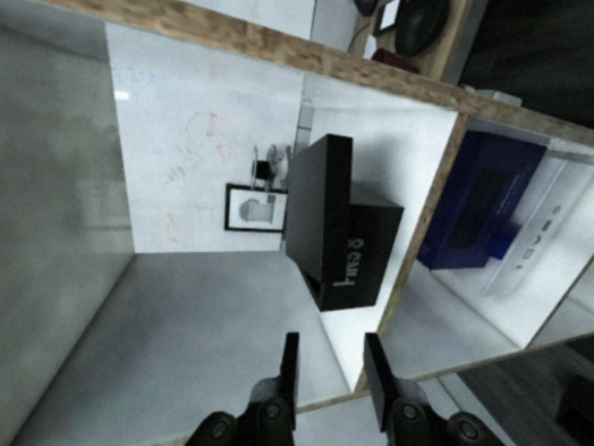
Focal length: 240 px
Prompt: Estimate depth: the white box seen at x=545, y=194. (in mm)
Response: 264

Prompt: What distance is pixel x=137, y=402 from the camera at (mm)?
Response: 234

Prompt: Of pixel x=505, y=407 and the black bowl seen at x=430, y=10, which sits deeper in the scene?
Response: pixel x=505, y=407

Prompt: Judging from the image, how far is the black bowl seen at x=430, y=10 from pixel x=96, y=360 (mm)?
Response: 995

Prompt: Pixel x=39, y=359 is how far from the camera (mm)?
Response: 226

Prompt: Distance from camera to pixel x=96, y=360 minus distance to pixel x=289, y=58: what is it (mm)?
Response: 156

Prompt: Guess how far pixel x=316, y=194 is from the lens. (in mm)
Response: 167

